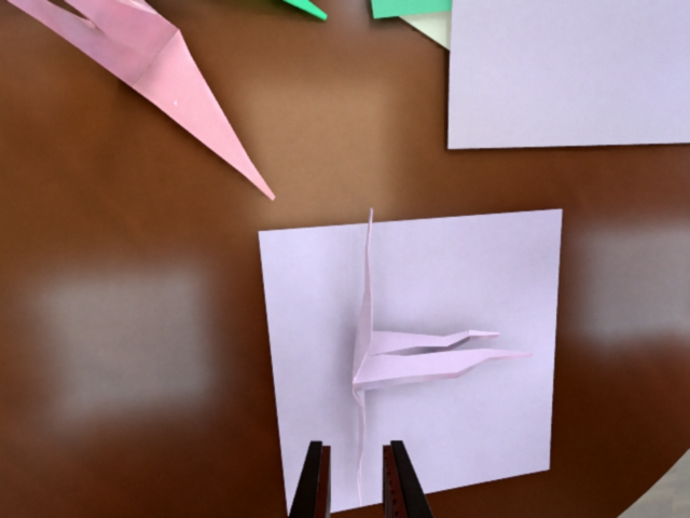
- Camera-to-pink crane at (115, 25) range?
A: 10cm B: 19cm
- A
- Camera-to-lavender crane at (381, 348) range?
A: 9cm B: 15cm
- B
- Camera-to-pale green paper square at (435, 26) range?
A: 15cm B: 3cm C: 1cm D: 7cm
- A
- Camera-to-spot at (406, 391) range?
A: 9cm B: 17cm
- B
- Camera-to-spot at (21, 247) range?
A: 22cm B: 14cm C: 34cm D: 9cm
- B
